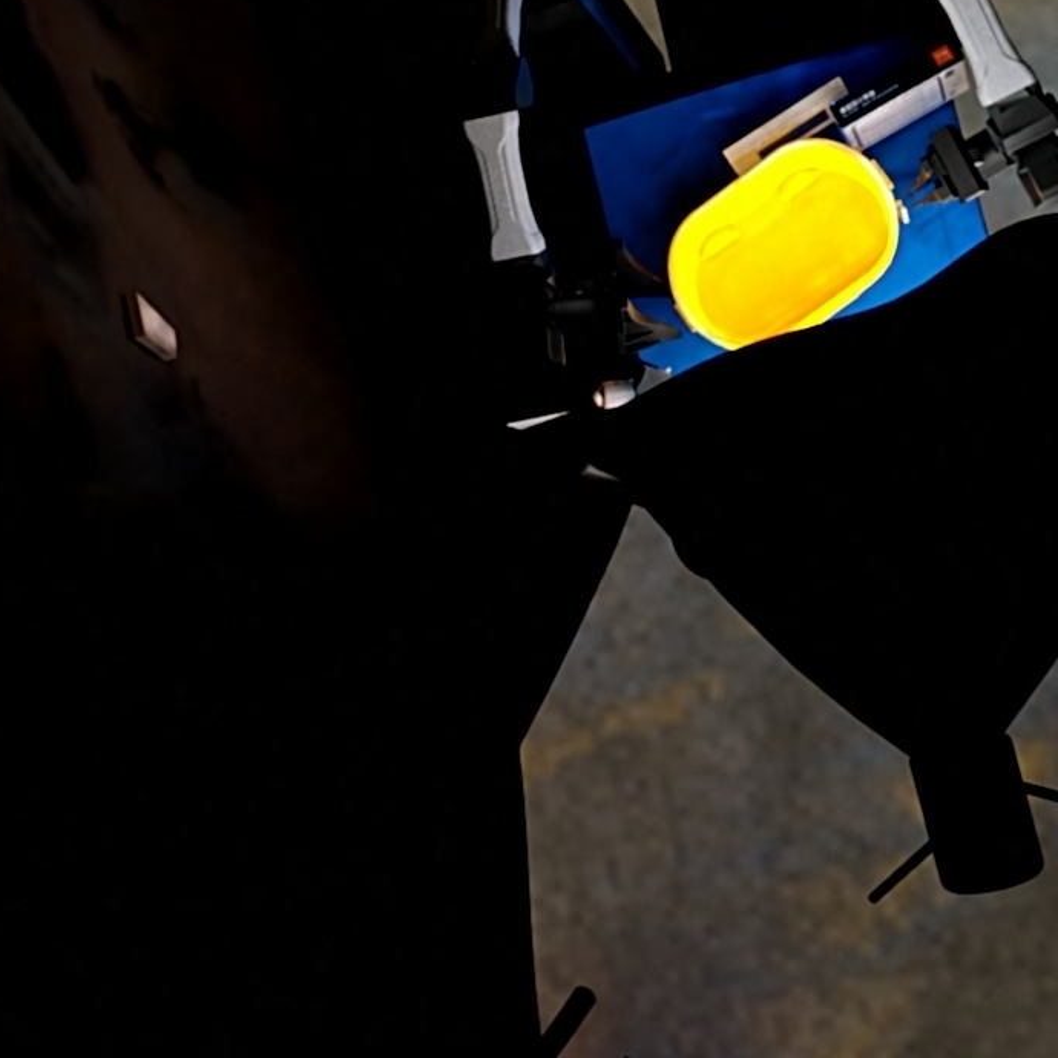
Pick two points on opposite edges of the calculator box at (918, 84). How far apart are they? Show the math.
True size ≈ 17.8 cm
Edge pixels: (838, 131), (965, 58)
Apparent size = √((965 − 838)² + (131 − 58)²) = 146 px
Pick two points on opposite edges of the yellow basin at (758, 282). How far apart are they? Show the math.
True size ≈ 30.7 cm
Edge pixels: (685, 320), (883, 173)
Apparent size = √((883 − 685)² + (320 − 173)²) = 247 px
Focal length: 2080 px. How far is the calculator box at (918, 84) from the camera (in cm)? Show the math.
Depth = focal length × true size ÷ apparent size = 2080 × 17.8 ÷ 146 = 253.6 cm
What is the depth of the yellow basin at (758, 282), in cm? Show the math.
Depth = focal length × true size ÷ apparent size = 2080 × 30.7 ÷ 247 = 258.5 cm
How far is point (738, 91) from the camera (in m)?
2.817
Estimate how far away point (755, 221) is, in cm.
278.2
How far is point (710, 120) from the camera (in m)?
2.824
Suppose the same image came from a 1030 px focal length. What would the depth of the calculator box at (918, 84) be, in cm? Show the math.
Depth = focal length × true size ÷ apparent size = 1030 × 17.8 ÷ 146 = 125.6 cm
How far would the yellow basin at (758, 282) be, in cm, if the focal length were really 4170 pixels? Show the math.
Depth = focal length × true size ÷ apparent size = 4170 × 30.7 ÷ 247 = 518.3 cm
